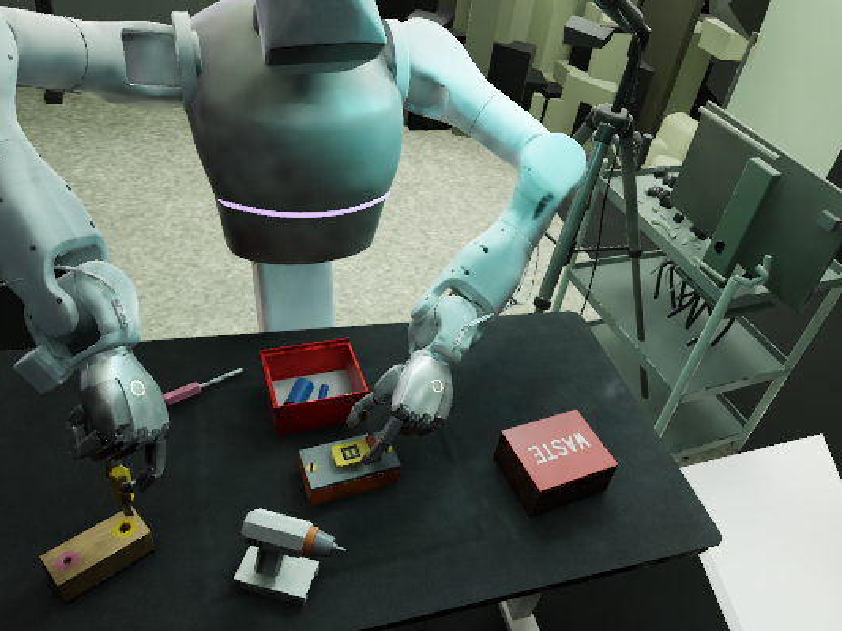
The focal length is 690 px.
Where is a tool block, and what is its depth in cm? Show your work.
Location: (98, 559)
Endpoints: (85, 531), (112, 577)
Apparent size = sqrt((112 - 85)^2 + (577 - 531)^2) = 53 px
Real size ≈ 7.0 cm
Distance from the camera = focal length * real size / apparent size = 690 * 7.0 / 53 = 91.1 cm
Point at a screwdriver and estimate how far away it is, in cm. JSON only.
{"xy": [120, 473], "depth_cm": 83.7}
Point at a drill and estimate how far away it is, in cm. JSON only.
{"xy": [267, 574], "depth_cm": 91.1}
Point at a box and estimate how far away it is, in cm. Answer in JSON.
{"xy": [563, 495], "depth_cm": 108.6}
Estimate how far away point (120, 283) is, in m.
0.804
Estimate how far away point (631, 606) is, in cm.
181.2
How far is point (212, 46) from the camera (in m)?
1.031
